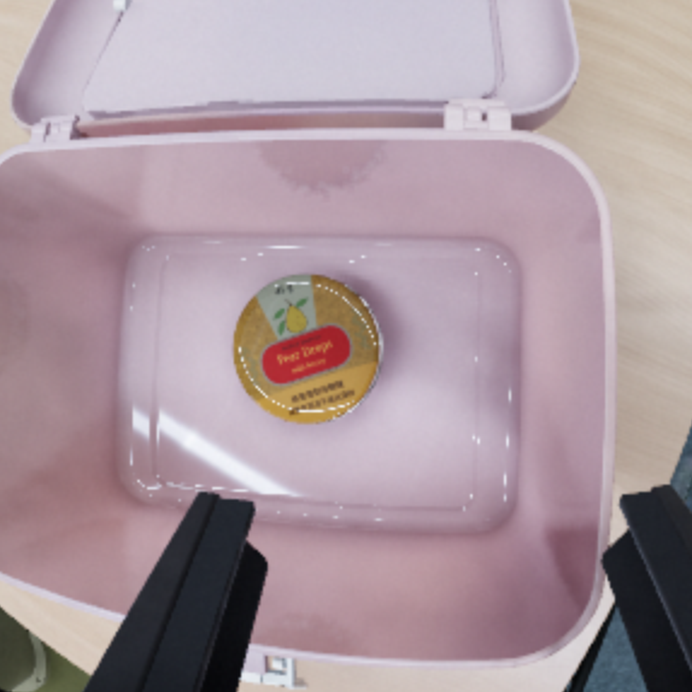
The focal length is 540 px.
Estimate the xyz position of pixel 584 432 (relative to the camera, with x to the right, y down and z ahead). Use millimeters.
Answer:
(70, 28, 151)

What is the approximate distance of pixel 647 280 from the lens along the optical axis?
9.88 inches

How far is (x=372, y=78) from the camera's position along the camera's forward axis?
0.17m

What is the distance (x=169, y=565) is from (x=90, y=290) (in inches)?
7.69

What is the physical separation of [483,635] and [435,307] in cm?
15.9

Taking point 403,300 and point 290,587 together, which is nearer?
point 290,587

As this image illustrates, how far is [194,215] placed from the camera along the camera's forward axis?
0.794 feet

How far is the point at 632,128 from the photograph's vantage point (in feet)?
0.83

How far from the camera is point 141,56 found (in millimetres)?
189

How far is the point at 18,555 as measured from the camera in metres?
0.18

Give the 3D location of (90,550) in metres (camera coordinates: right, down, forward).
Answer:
(-0.106, 0.088, 0.200)

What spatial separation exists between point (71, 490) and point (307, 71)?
215mm

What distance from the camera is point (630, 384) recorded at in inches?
9.89

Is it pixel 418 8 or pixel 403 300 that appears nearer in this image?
pixel 418 8

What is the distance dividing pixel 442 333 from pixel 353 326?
4.8 centimetres

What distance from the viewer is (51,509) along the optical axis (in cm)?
21.7

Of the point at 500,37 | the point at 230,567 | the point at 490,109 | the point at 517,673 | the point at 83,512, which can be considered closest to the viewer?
the point at 230,567

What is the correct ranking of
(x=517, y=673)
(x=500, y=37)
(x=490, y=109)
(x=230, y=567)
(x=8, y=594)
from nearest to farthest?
(x=230, y=567) → (x=490, y=109) → (x=500, y=37) → (x=517, y=673) → (x=8, y=594)

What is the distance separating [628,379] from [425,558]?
0.440 feet

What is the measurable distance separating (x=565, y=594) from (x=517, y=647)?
2.3 cm

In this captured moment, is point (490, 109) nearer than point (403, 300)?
Yes

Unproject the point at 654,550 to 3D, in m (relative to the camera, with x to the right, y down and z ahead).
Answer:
(0.055, 0.041, 0.086)

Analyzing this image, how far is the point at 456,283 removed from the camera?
263 mm
